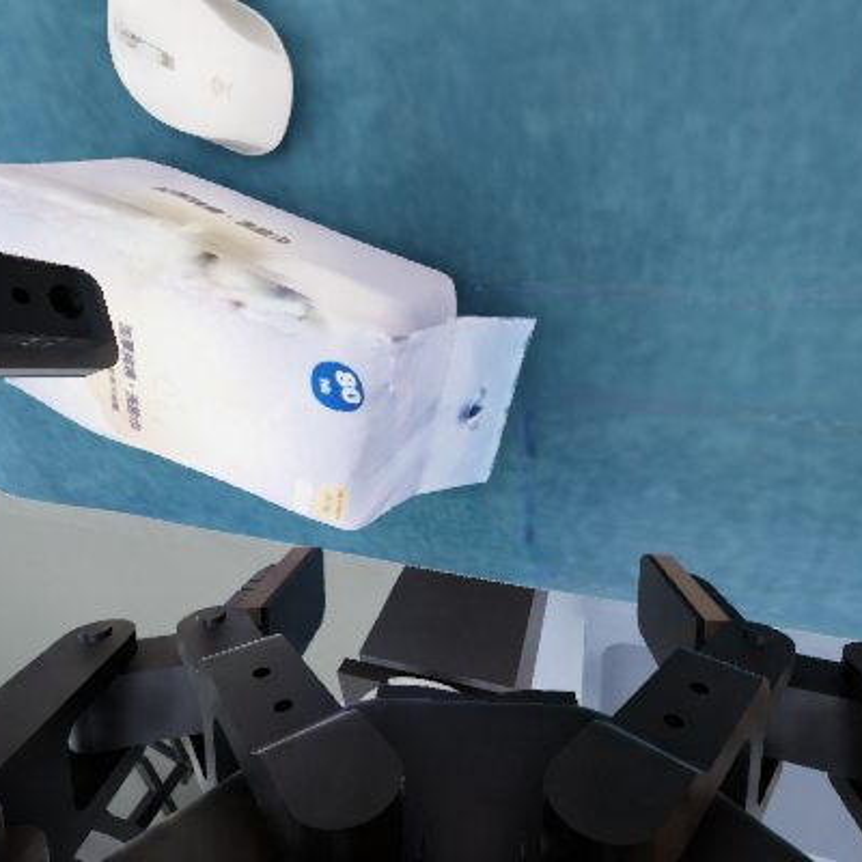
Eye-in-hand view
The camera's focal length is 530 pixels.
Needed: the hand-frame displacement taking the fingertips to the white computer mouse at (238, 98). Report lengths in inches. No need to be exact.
Move the gripper 4 inches to the left, 7 inches up and 4 inches forward.

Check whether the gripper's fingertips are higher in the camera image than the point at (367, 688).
Yes.

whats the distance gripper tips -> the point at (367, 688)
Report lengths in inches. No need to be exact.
roughly 15 inches

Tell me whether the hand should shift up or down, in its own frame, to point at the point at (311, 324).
In the end effector's frame, pointing straight at the point at (311, 324) requires the gripper to move up.

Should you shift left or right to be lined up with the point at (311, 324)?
left

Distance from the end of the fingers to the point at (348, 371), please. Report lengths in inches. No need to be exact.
Close to 4 inches.

